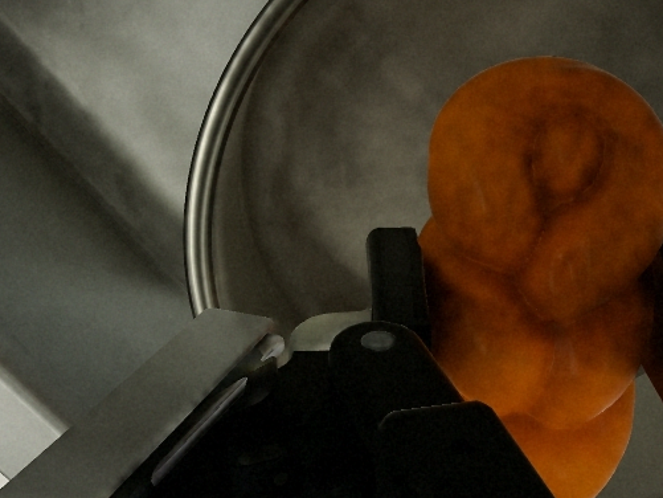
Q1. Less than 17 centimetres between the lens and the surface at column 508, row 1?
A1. no

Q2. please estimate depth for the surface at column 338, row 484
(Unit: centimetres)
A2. ~12.3 centimetres

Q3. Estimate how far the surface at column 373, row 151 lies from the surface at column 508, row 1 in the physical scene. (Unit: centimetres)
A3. ~4.3 centimetres

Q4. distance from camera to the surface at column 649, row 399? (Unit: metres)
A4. ~0.223 metres

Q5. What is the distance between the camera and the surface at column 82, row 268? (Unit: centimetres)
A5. ~20.4 centimetres

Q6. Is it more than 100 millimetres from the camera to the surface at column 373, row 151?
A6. yes

